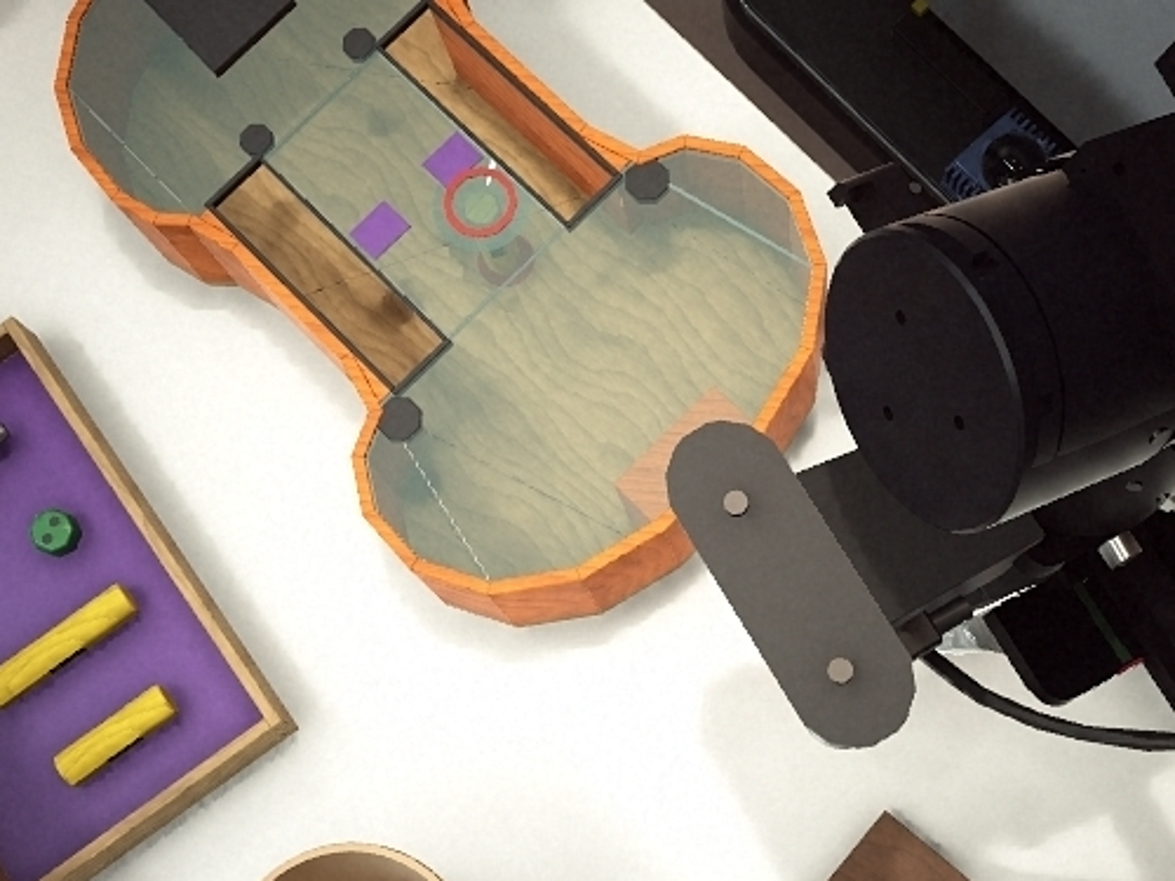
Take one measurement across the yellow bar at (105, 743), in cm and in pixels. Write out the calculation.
Physical size ≈ 4.1 cm
Endpoints: (61, 775), (171, 696)
Size in pixels = √((171 − 61)² + (775 − 696)²) = 135 px
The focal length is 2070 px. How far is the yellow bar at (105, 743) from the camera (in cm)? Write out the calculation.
Depth = focal length × physical size ÷ size in pixels = 2070 × 4.1 ÷ 135 = 62.9 cm
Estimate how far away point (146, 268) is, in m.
0.701
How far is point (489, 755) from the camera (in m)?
0.652
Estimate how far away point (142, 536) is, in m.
0.672
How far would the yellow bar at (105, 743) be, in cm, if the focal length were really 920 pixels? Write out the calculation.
Depth = focal length × physical size ÷ size in pixels = 920 × 4.1 ÷ 135 = 27.9 cm
